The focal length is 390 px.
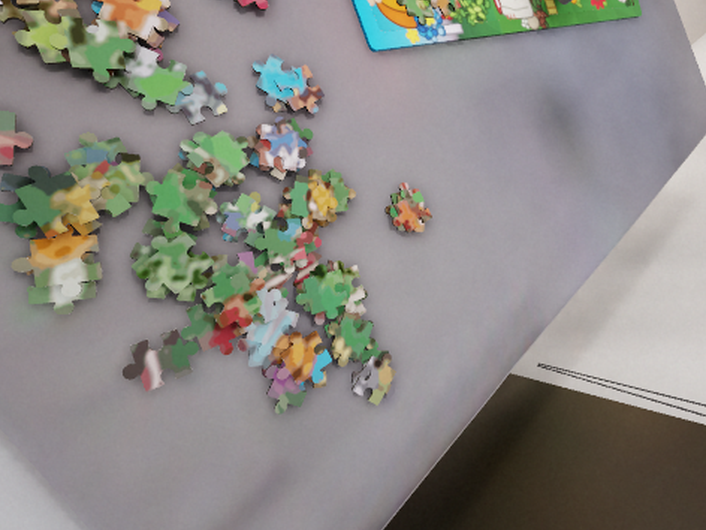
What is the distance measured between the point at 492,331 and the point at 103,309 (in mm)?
280

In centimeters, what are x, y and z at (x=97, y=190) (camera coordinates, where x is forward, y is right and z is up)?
(22.1, -13.3, 4.0)

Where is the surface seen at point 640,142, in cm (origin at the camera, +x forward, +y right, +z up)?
(44.3, 36.0, 15.2)

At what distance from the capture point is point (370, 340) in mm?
281

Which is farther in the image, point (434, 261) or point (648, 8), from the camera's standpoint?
point (648, 8)

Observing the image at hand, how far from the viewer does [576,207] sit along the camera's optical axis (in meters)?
0.388

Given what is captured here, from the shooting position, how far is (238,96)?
25.9cm

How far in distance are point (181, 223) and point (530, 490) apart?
0.396m

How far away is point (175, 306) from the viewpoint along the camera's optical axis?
0.241m

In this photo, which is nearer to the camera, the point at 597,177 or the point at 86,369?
the point at 86,369

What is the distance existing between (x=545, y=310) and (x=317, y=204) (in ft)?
0.805

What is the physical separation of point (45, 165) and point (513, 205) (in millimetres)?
339

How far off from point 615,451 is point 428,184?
0.313 metres

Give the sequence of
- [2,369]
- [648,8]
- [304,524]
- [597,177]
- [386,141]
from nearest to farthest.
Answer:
[2,369] → [304,524] → [386,141] → [597,177] → [648,8]

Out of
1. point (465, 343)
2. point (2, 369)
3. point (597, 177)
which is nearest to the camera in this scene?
point (2, 369)

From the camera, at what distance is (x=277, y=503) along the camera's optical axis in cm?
25.9

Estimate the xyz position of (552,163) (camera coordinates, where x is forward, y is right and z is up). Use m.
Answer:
(0.376, 0.206, 0.104)

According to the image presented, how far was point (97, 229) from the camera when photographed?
0.228 m

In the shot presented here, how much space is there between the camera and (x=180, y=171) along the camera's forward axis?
240 mm

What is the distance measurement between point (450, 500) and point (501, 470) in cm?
6.4

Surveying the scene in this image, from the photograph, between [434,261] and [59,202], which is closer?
[59,202]

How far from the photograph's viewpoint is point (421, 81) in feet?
1.037

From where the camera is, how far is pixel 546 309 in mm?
363
